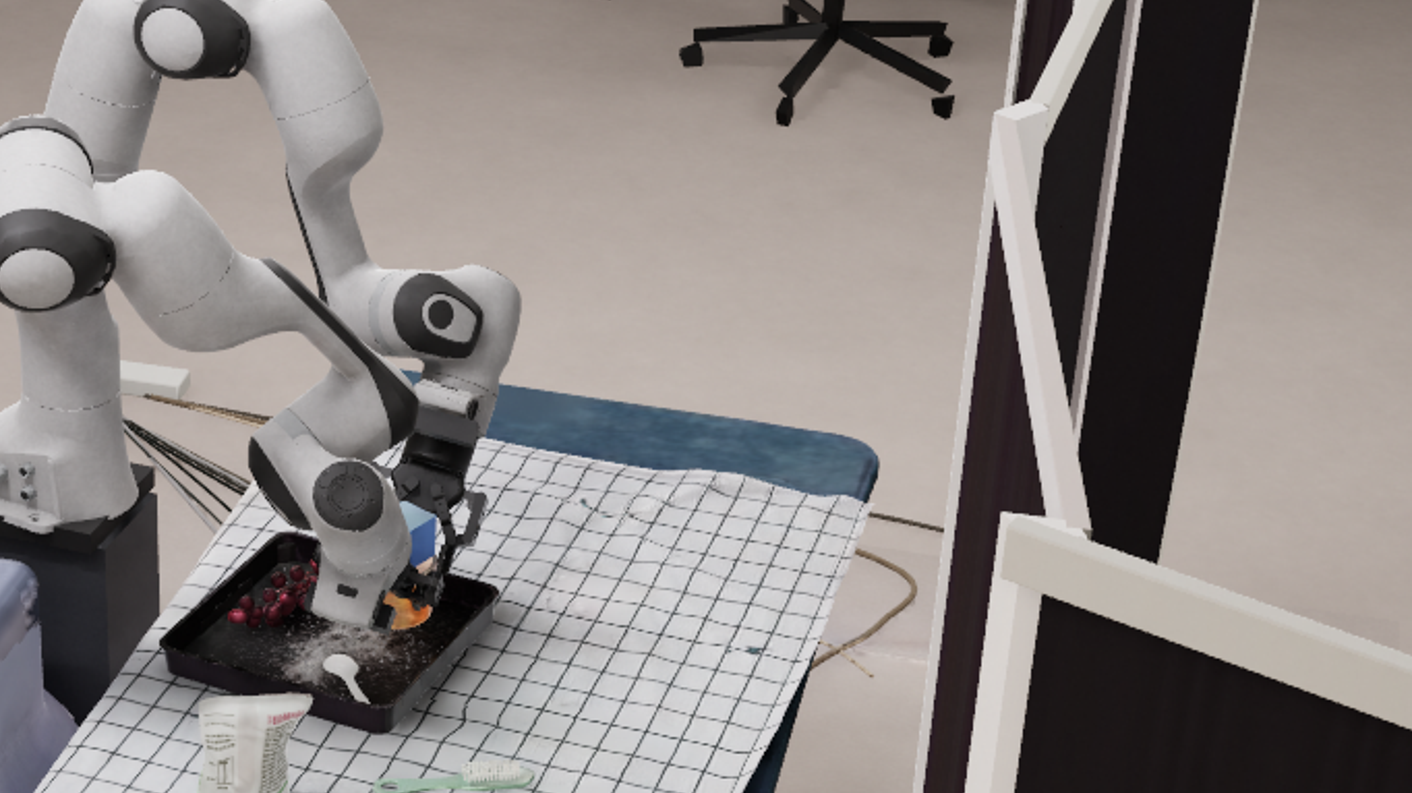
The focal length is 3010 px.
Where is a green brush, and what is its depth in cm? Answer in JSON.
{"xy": [468, 781], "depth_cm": 305.8}
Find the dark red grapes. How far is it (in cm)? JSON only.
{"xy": [280, 611], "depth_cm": 327.0}
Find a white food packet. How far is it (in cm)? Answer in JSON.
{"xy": [234, 781], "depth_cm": 292.0}
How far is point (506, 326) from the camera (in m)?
3.316
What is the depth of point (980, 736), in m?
1.516
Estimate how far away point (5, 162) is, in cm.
274.7
